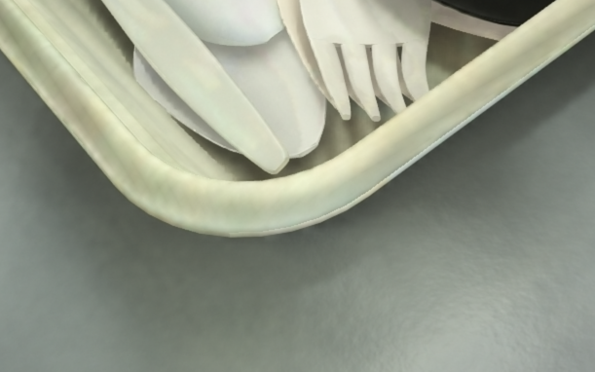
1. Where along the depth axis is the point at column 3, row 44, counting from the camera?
158 millimetres, roughly.
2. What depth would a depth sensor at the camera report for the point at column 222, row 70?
Close to 190 millimetres.
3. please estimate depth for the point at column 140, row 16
About 205 millimetres.
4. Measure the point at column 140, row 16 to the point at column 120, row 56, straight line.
Approximately 12 millimetres.
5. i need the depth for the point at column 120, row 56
The depth is 212 millimetres.
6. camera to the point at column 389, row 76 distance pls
It's about 191 millimetres away.
